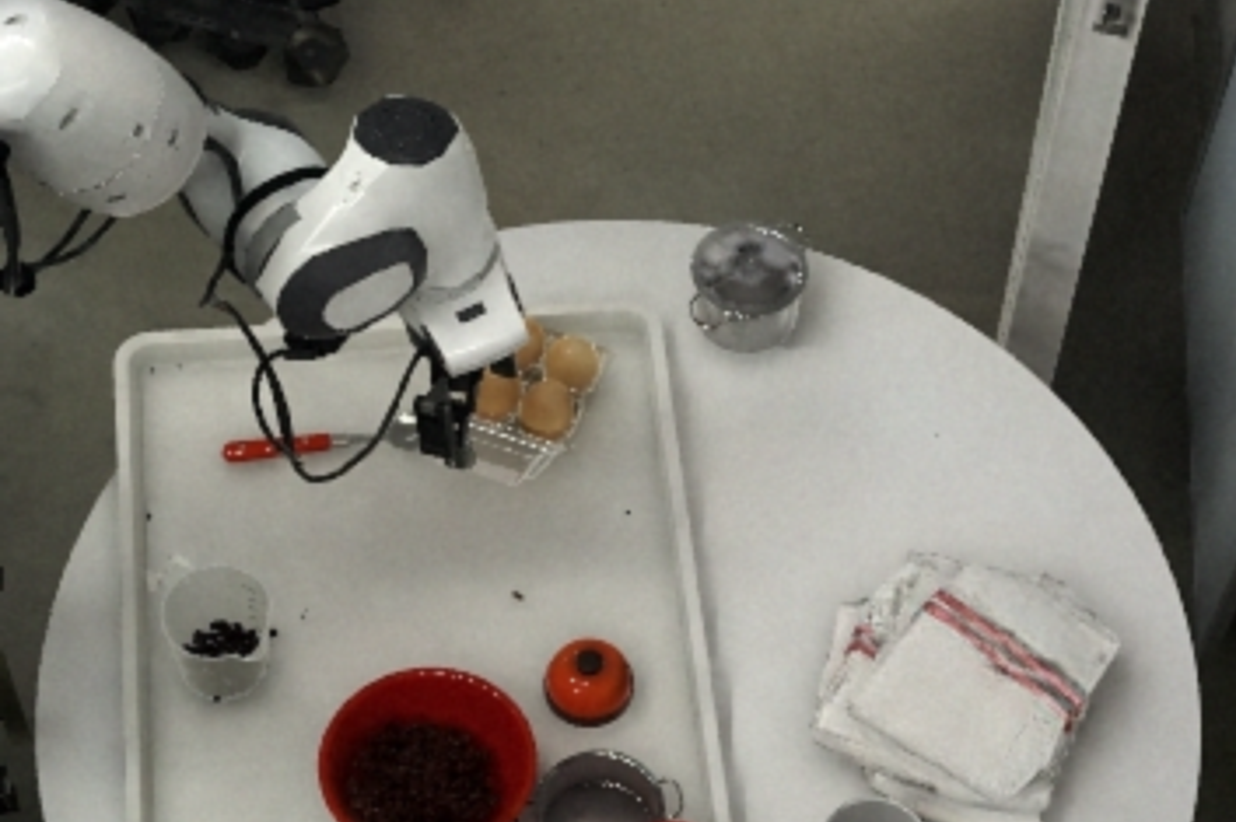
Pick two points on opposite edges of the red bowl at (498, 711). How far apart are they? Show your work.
Real size ≈ 16.1 cm
Opposite edges: (319, 764), (535, 764)
Size in pixels = 535 − 319 = 216 px
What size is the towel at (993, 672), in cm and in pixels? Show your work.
Real size ≈ 16.2 cm
Opposite edges: (894, 615), (1076, 720)
Size in pixels = √((1076 − 894)² + (720 − 615)²) = 210 px
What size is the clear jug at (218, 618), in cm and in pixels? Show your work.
Real size ≈ 10.9 cm
Opposite edges: (195, 563), (249, 692)
Size in pixels = √((249 − 195)² + (692 − 563)²) = 140 px
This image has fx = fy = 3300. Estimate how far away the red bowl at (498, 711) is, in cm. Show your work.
Depth = focal length × real size / size in pixels = 3300 × 16.1 / 216 = 246.0 cm
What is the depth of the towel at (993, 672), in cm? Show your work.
Depth = focal length × real size / size in pixels = 3300 × 16.2 / 210 = 254.6 cm
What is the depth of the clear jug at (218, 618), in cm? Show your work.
Depth = focal length × real size / size in pixels = 3300 × 10.9 / 140 = 256.9 cm
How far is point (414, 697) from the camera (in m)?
2.53
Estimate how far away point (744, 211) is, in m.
3.78
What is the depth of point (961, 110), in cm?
389.9
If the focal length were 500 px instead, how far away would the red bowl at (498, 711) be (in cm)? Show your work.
Depth = focal length × real size / size in pixels = 500 × 16.1 / 216 = 37.3 cm
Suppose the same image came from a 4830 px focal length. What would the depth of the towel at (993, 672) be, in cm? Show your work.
Depth = focal length × real size / size in pixels = 4830 × 16.2 / 210 = 372.6 cm
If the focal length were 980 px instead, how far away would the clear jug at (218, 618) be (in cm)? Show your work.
Depth = focal length × real size / size in pixels = 980 × 10.9 / 140 = 76.3 cm
